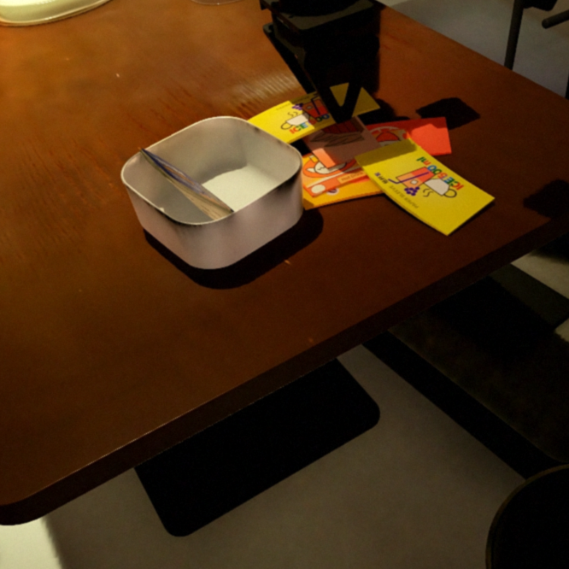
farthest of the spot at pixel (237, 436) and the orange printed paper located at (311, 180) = the spot at pixel (237, 436)
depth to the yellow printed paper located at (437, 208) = 588 millimetres
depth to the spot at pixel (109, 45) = 885 millimetres
